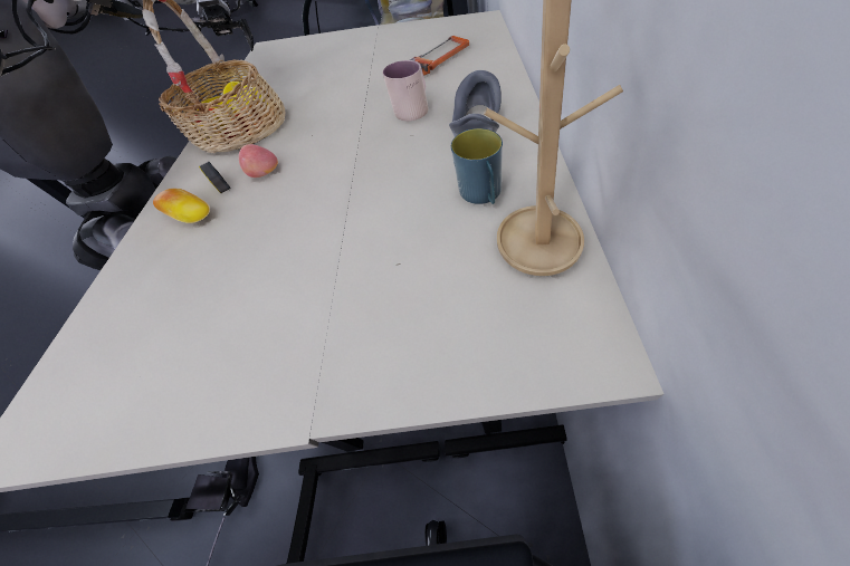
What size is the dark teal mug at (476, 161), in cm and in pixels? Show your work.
Physical size ≈ 12.2 cm
Opposite edges: (476, 128), (476, 204)
Size in the image = 204 − 128 = 76 px
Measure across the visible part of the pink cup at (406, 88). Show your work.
Physical size ≈ 12.2 cm
Opposite edges: (399, 61), (415, 119)
Size in the image = √((415 − 399)² + (119 − 61)²) = 60 px
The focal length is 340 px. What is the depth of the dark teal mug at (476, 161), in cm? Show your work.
Depth = focal length × physical size / size in the image = 340 × 12.2 / 76 = 54.6 cm
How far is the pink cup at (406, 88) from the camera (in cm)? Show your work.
Depth = focal length × physical size / size in the image = 340 × 12.2 / 60 = 69.1 cm
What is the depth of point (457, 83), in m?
0.838
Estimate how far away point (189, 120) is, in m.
0.670
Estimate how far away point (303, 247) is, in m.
0.553
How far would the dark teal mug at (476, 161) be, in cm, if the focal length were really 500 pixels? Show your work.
Depth = focal length × physical size / size in the image = 500 × 12.2 / 76 = 80.3 cm
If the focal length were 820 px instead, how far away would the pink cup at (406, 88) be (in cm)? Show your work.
Depth = focal length × physical size / size in the image = 820 × 12.2 / 60 = 166.7 cm
